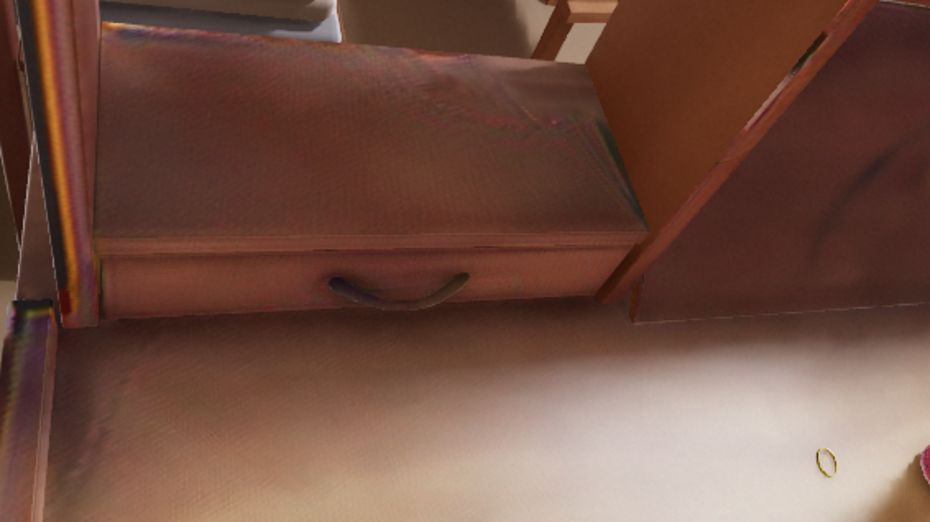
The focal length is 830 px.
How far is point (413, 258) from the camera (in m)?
0.417
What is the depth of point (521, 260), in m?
0.446
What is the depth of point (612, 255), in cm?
46.9
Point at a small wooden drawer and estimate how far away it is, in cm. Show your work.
Pixel: (426, 268)
Edges: (102, 287), (612, 272)
Apparent span = sqrt((612 - 102)^2 + (287 - 272)^2) = 510 px
True span: about 26.5 cm
Distance = focal length * true span / apparent span = 830 * 26.5 / 510 = 43.1 cm
